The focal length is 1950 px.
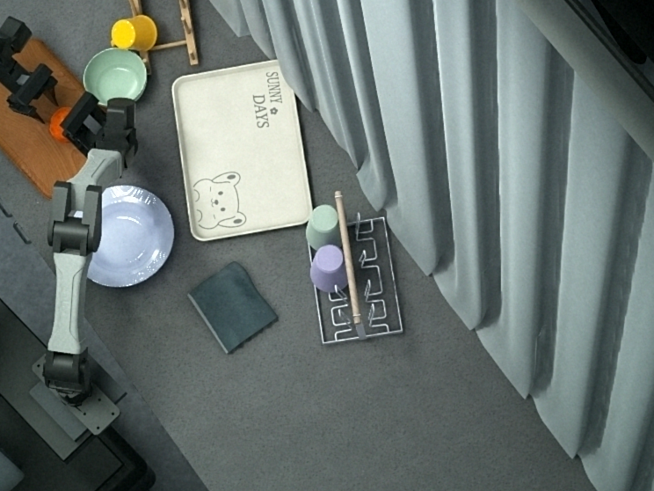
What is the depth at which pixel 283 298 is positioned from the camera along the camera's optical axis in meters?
4.031

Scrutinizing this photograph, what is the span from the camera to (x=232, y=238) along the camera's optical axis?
4.084 meters

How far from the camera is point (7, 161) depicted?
418.8cm

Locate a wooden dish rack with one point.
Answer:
[193,58]

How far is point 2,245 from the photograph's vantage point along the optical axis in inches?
196.41

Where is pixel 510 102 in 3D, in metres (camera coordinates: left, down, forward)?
(-0.253, -0.197, 2.690)

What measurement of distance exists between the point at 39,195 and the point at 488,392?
3.433 feet

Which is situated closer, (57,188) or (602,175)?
(602,175)

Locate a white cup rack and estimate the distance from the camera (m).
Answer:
(346,253), 3.874 m

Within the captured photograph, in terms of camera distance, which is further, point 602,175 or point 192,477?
point 192,477

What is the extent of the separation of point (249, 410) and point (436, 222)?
23.01 inches

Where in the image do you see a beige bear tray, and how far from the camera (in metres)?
(223, 192), 4.113 metres

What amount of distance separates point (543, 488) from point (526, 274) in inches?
30.28

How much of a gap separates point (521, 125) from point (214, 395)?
1.478m

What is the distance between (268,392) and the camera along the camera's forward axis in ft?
13.021

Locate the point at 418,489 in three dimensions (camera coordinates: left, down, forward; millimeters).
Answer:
(-183, 486, 3876)

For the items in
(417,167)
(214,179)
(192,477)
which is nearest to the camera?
(417,167)

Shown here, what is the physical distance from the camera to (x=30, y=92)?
398.1cm

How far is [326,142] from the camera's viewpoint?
4.135 meters

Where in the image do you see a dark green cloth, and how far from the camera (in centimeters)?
[240,307], 402.3 centimeters

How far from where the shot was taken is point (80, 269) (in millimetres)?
3684

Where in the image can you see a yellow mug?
(137, 39)
